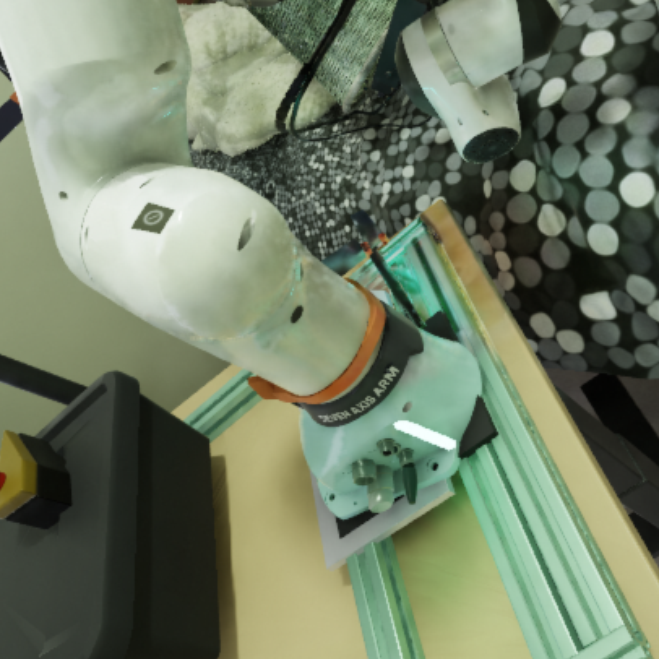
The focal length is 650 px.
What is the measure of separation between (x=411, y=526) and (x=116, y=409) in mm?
362

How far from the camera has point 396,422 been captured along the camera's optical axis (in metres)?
0.592

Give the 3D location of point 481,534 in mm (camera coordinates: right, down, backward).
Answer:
(150, 197, -629)

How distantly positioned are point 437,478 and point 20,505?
1.496 ft

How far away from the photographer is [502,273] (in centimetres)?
88.9

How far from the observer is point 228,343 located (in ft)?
1.504

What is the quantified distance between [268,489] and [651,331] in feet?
1.736

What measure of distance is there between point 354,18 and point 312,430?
0.586m

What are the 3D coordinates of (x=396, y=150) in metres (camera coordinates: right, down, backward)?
(0.114, -0.295, -1.039)

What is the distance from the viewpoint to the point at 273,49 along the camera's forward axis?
142.1 cm

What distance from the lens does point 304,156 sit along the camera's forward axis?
1.229 metres

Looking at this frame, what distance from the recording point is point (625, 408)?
1196mm

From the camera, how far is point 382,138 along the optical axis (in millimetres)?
1087

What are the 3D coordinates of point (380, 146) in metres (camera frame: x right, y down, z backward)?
(0.091, -0.312, -1.081)

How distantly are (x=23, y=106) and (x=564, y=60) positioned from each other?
67.9 centimetres

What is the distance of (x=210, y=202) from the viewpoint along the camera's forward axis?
1.259ft

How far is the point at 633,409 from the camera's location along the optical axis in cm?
118.4
